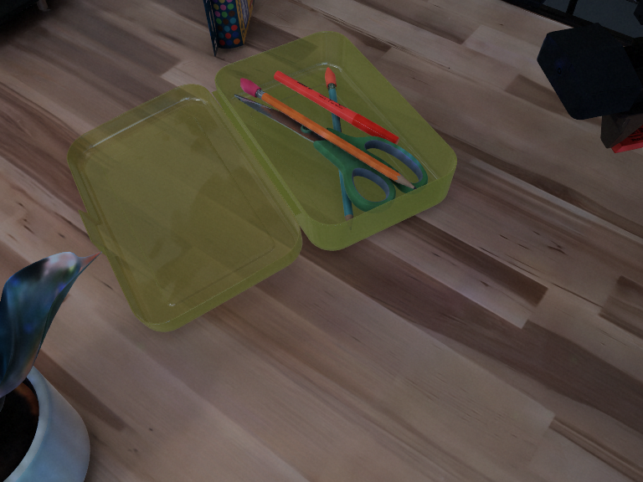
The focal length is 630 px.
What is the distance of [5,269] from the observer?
507mm

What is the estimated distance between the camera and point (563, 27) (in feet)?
2.210

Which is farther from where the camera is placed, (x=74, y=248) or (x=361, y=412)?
(x=74, y=248)

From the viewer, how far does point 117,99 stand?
62.2 centimetres

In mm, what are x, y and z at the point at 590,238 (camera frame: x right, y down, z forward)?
(217, -2, 512)

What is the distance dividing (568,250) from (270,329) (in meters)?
0.244

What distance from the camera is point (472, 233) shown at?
51.7 centimetres

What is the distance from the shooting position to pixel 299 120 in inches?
21.98

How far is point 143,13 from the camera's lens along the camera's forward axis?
2.311 feet

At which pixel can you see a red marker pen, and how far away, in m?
[316,97], 0.584 m

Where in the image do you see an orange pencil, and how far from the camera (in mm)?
(249, 86), 577 mm

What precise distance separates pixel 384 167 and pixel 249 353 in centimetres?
18.8

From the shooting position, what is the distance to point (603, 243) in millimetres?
508

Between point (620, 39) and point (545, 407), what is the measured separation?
0.432m

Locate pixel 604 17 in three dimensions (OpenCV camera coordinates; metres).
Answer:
(0.901, -0.712, 2.015)

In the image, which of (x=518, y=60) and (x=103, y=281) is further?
(x=518, y=60)

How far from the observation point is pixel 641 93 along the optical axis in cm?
40.4

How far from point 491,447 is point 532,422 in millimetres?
34

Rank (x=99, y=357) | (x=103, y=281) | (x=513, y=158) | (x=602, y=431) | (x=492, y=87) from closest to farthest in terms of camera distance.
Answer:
(x=602, y=431)
(x=99, y=357)
(x=103, y=281)
(x=513, y=158)
(x=492, y=87)
